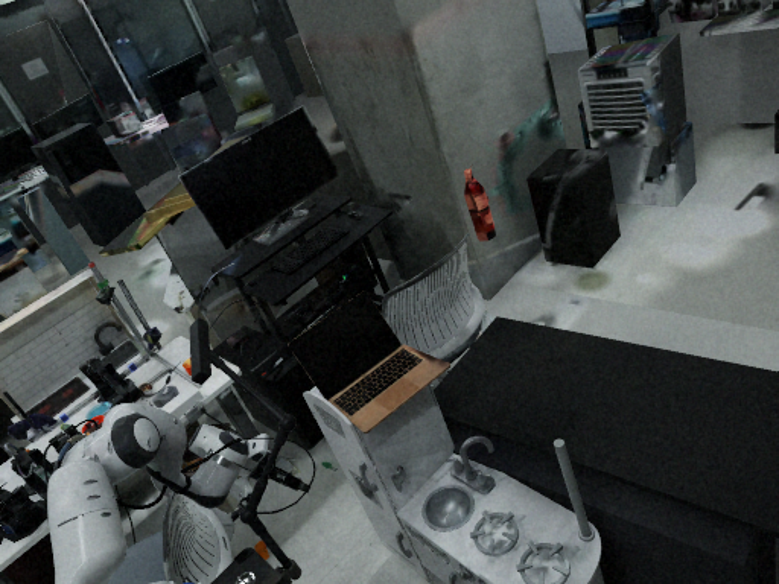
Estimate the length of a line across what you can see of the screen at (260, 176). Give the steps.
Real size ≈ 52.5 cm
Edge pixels: (240, 140), (291, 230)
Size in the image = √((291 - 240)² + (230 - 140)²) = 103 px
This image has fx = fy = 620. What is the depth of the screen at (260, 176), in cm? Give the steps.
Depth = focal length × real size / size in the image = 620 × 52.5 / 103 = 316.0 cm
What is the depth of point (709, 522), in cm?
157.2
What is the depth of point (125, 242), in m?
3.15
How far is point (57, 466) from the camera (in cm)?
116.4
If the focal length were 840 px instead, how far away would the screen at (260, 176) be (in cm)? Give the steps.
Depth = focal length × real size / size in the image = 840 × 52.5 / 103 = 428.2 cm
